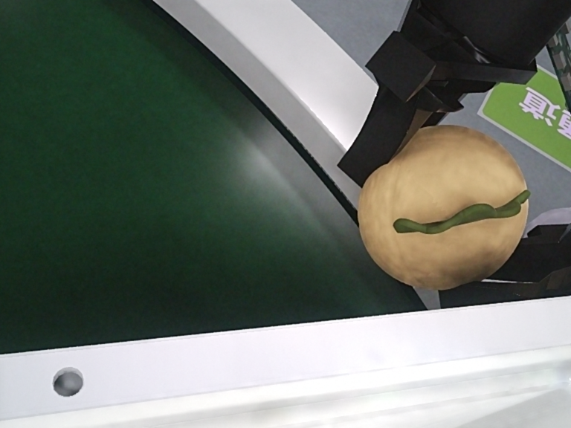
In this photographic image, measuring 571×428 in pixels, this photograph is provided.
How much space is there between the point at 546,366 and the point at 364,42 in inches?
62.64

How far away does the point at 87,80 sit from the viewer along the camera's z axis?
43.5 cm

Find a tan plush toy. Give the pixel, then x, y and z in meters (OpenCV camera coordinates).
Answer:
(419, 206), at (0.060, -0.003, 0.291)

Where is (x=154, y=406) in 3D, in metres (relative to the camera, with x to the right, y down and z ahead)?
(-0.027, 0.039, 0.133)

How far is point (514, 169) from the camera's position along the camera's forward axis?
0.31 meters

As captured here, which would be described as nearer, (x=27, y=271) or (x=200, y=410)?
(x=200, y=410)

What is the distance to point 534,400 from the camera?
0.637 ft

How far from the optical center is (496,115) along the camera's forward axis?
1.69 metres

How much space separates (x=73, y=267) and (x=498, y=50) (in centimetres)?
25.5

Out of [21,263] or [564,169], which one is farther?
[564,169]

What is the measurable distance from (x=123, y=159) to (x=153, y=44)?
3.95 inches

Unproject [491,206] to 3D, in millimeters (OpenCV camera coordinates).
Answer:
(89, -3, 279)

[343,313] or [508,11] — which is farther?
[343,313]

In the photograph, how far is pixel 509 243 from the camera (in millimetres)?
309

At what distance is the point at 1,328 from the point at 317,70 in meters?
0.26

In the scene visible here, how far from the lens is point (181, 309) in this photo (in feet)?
1.24

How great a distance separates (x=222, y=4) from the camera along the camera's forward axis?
1.473 feet

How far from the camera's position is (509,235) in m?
0.31
